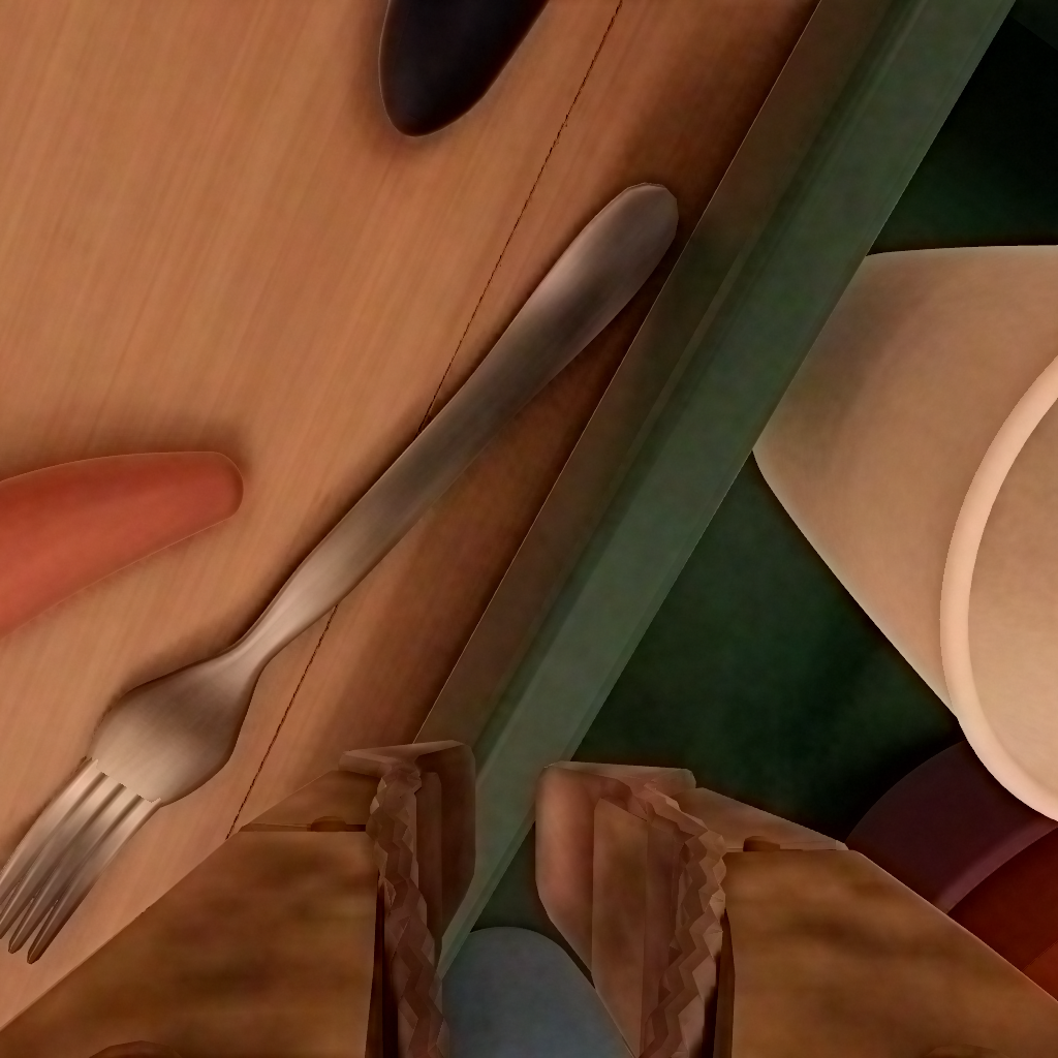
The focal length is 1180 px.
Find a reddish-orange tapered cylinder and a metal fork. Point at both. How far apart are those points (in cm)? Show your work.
Reddish-orange tapered cylinder: pixel (136, 502), depth ≈ 21.6 cm
Metal fork: pixel (84, 828), depth ≈ 25.4 cm
Gap across the image ≈ 7.3 cm
Depth gap = 25.4 - 21.6 = 3.8 cm
Straight-line distance = √(gap across the image² + depth gap²) = √(7.3² + 3.8²) = 8.2 cm
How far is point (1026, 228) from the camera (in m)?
0.251
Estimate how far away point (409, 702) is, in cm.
26.3
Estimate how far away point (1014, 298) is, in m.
0.169
